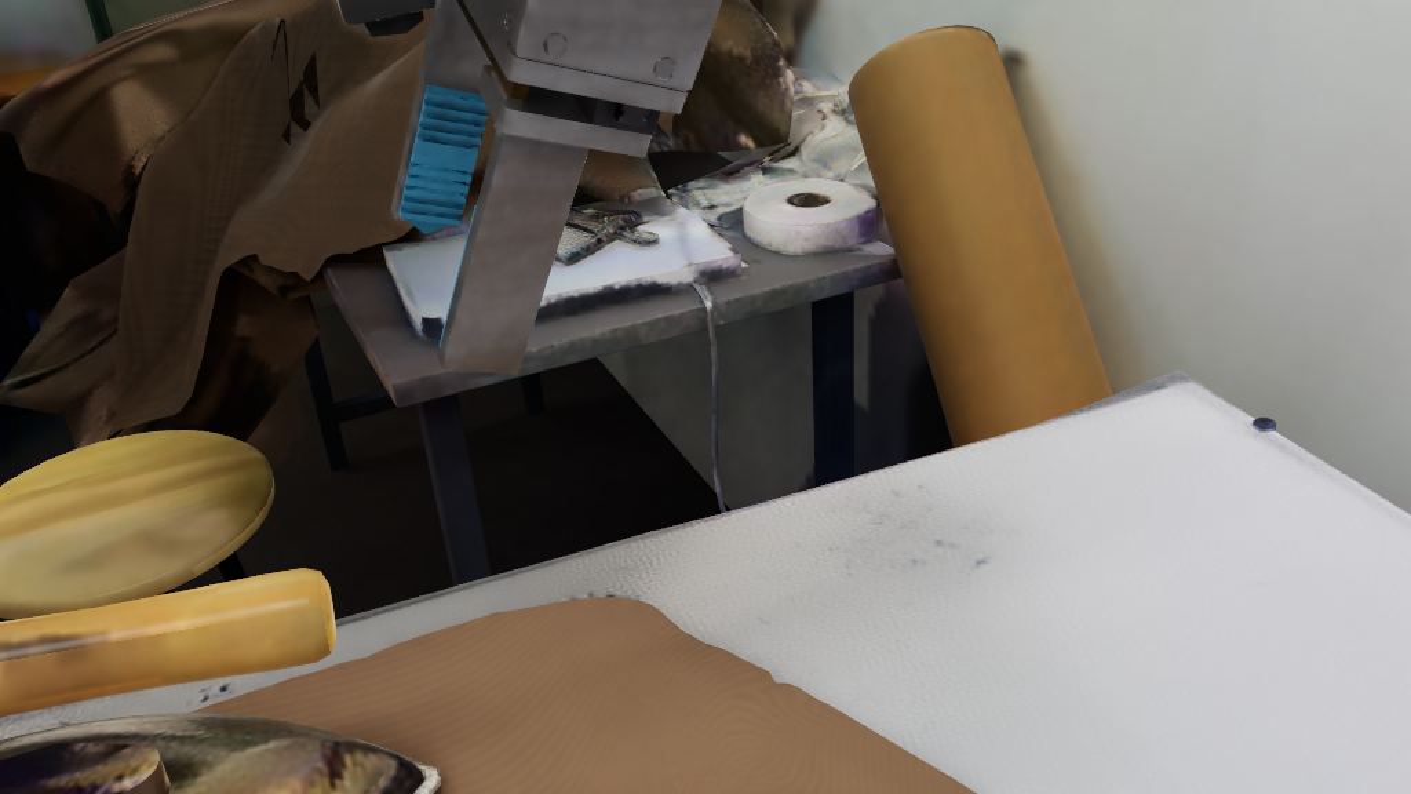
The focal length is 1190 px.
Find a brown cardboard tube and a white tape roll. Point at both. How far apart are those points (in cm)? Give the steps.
Brown cardboard tube: at (1009, 244), depth: about 92.3 cm
White tape roll: at (780, 208), depth: about 107.4 cm
Offset in the image plane: about 17.5 cm
Depth offset = 107.4 - 92.3 = 15.1 cm
Distance = sqrt(offset in the image plane^2 + depth offset^2) = sqrt(17.5^2 + 15.1^2) = 23.1 cm
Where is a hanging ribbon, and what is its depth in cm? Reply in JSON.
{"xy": [708, 308], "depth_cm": 96.2}
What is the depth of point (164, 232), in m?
1.199
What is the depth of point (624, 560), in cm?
56.2
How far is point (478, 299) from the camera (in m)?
0.323
